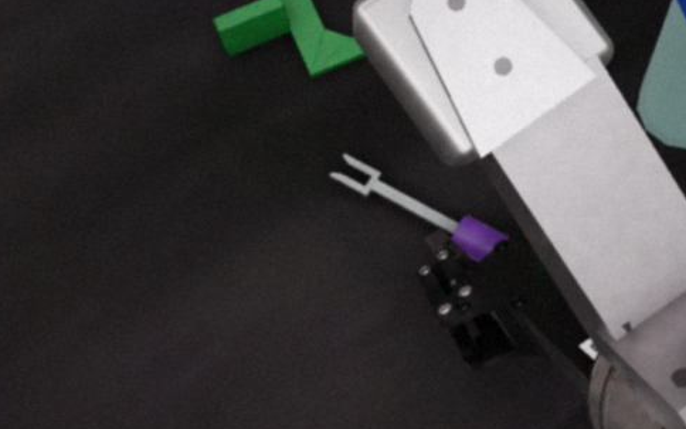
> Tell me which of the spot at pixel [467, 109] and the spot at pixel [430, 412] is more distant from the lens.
spot at pixel [430, 412]
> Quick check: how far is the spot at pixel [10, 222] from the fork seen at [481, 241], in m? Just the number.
0.242
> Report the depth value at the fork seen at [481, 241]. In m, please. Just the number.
0.426
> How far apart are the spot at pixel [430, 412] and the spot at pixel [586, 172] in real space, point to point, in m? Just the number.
0.228
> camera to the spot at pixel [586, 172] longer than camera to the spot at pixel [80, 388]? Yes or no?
no
